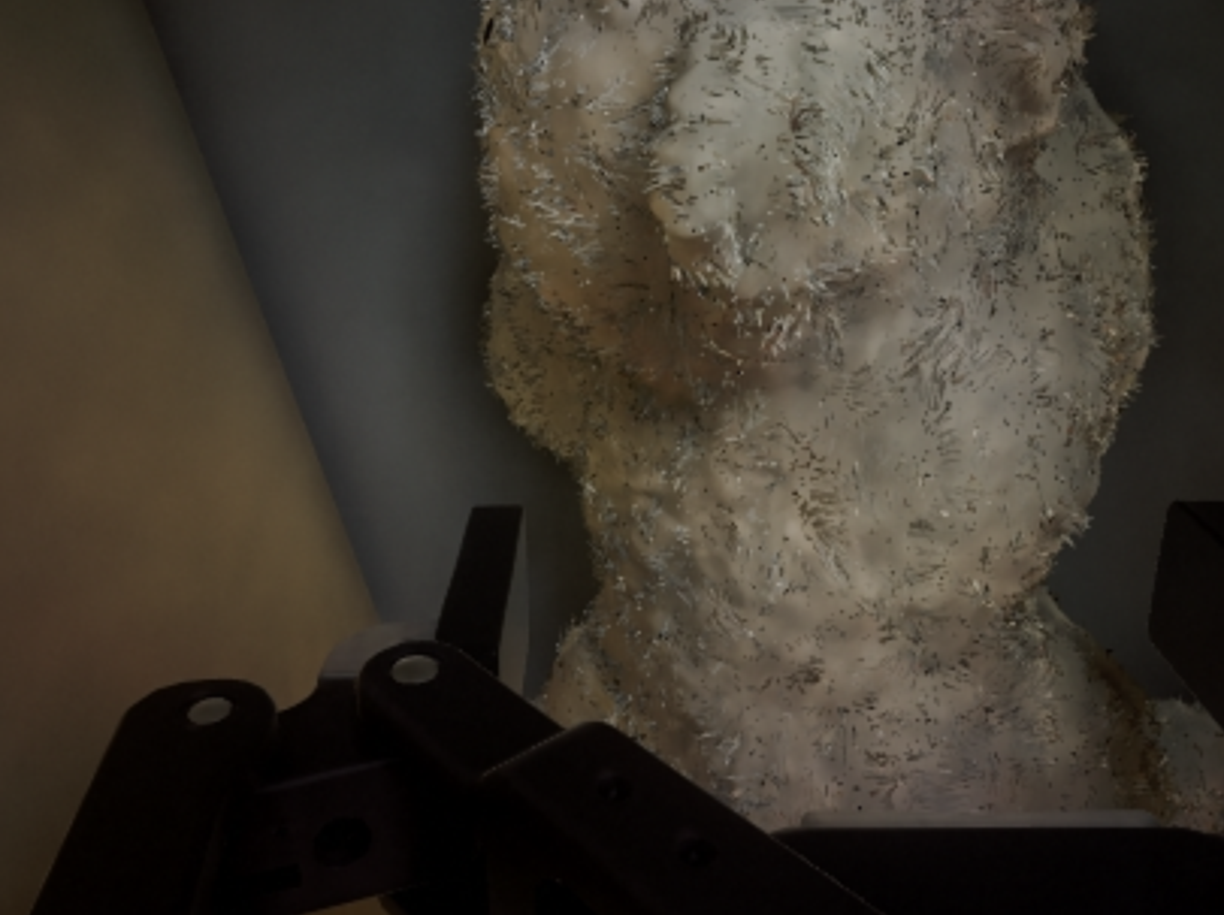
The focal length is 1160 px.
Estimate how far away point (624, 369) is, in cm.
14.4
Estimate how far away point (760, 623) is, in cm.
14.3
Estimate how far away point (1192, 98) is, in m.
0.187
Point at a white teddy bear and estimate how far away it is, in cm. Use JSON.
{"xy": [914, 285], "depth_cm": 13.7}
